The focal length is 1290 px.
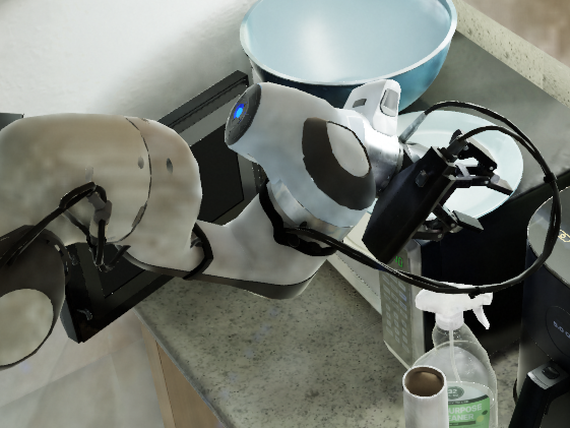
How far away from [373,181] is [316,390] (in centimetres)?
58.6

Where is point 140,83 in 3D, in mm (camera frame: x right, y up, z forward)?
(-212, 191, 1892)

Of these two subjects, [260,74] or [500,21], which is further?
[260,74]

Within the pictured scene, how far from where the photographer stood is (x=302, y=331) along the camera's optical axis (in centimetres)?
187.5

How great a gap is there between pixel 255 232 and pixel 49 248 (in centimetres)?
32.2

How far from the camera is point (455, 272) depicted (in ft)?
5.36

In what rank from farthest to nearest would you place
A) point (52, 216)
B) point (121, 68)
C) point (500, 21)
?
1. point (121, 68)
2. point (500, 21)
3. point (52, 216)

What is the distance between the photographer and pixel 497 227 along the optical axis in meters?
1.63

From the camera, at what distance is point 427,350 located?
5.535ft

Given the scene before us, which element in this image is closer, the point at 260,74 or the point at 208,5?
the point at 260,74

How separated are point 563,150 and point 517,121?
3.43 inches

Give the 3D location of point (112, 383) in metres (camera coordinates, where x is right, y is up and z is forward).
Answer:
(-0.291, -0.286, 2.189)

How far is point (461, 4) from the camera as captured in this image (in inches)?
77.03

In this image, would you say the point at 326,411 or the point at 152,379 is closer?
the point at 326,411

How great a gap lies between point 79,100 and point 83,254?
0.748ft

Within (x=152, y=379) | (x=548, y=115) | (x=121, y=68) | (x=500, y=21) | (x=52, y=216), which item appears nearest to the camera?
(x=52, y=216)

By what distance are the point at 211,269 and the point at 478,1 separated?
418 mm

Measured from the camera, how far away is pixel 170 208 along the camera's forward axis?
3.570 ft

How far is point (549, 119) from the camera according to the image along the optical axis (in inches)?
68.28

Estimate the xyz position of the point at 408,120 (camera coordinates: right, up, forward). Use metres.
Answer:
(0.167, 0.126, 1.734)

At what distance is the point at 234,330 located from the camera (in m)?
1.89

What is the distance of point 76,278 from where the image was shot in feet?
5.90

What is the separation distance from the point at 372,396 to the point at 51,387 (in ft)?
2.01
